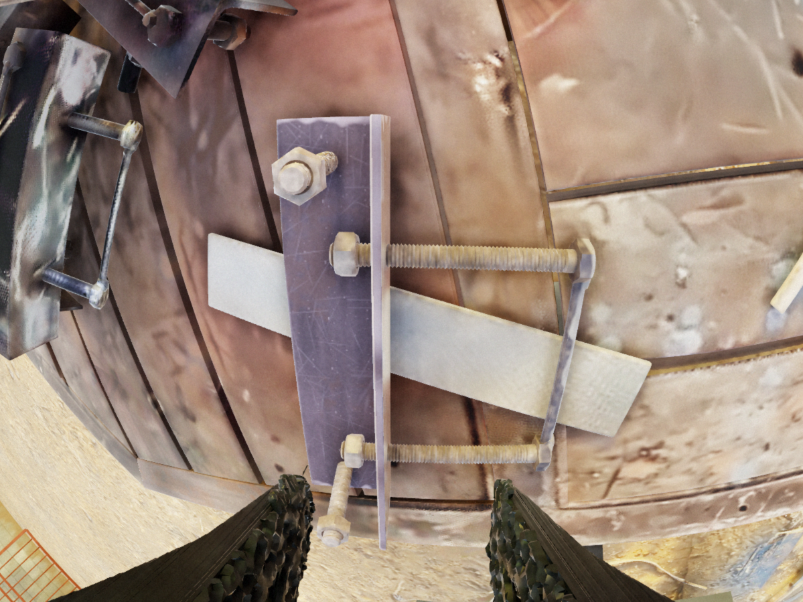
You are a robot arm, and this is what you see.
The lateral offset of the loose steel bracket at (159, 2) from the gripper fingertips is 0.084 m left.
The in-plane displacement between the gripper axis and the metal angle bracket at (318, 211) amounts to 0.032 m left and 0.053 m up.
Lining up the fingers on point (23, 201) means moving them 0.181 m left and 0.065 m up.
The approach-axis offset between the TCP and point (189, 450) is 0.134 m.
The gap between the jaw tips and the bracket at (35, 110) is about 0.212 m.
For a straight-on approach to point (720, 173), shift the end effector 0.112 m right and 0.074 m up.
